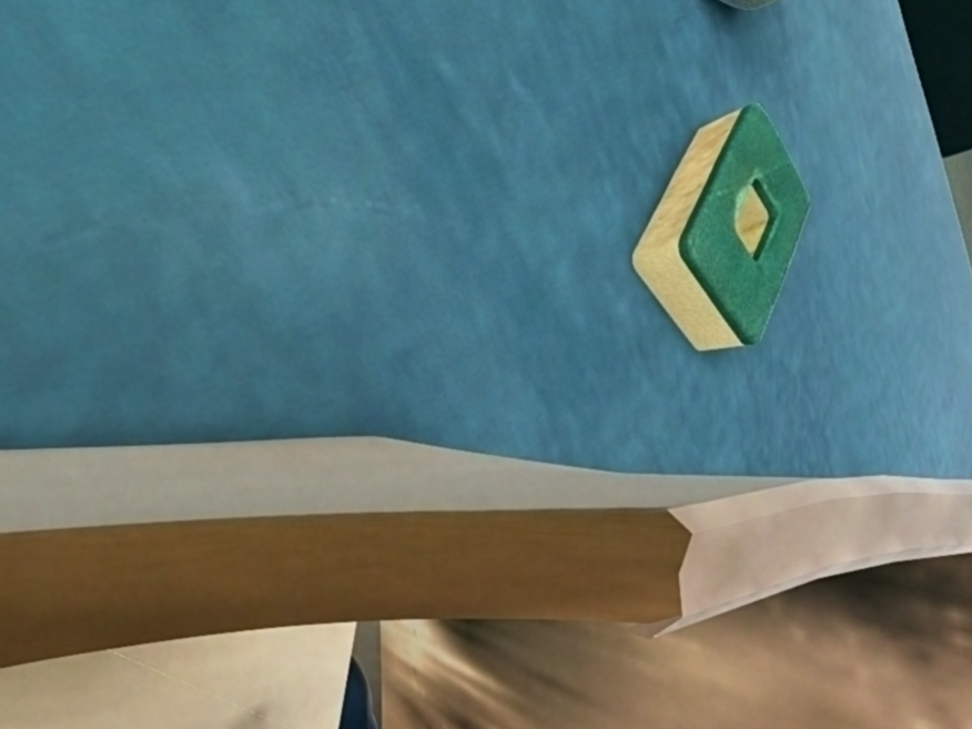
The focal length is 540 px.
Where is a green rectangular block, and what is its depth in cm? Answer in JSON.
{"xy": [717, 209], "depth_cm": 25.1}
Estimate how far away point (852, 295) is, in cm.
38.9
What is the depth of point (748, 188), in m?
0.267
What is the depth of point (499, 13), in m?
0.228
